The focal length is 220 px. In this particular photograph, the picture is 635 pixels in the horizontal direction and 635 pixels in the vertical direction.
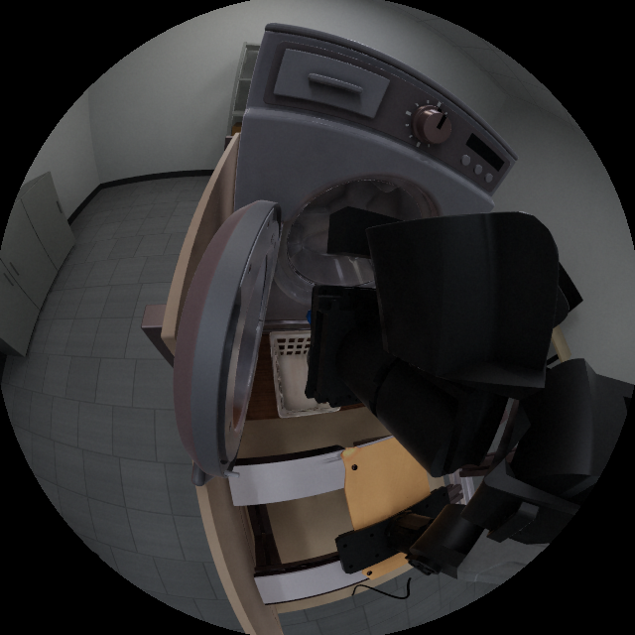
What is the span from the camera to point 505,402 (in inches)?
2.29

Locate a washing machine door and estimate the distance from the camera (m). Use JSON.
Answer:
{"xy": [202, 355], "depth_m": 0.080}

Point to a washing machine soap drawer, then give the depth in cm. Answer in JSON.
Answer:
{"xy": [327, 89], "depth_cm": 12.6}

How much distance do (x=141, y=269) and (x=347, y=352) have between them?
6.329 ft

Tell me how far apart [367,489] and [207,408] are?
279 mm

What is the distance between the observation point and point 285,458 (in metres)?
0.250

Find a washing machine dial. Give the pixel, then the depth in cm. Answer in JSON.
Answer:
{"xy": [430, 127], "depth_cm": 15.0}

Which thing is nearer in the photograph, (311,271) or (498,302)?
(498,302)

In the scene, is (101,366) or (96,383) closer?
(96,383)

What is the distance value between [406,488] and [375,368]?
0.281 m

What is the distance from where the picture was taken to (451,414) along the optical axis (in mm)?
69

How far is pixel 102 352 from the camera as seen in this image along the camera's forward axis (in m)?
0.969

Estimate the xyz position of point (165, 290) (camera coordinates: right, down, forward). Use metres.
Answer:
(-1.103, -0.198, 1.352)

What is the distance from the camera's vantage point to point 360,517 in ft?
0.700

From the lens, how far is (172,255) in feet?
5.010

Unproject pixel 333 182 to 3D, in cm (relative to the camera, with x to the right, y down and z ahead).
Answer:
(1.8, -14.5, 20.9)

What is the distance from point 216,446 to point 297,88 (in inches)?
10.47

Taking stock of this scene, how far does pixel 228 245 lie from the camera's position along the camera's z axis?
93mm

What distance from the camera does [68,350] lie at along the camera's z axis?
853 millimetres

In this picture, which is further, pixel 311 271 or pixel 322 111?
pixel 311 271
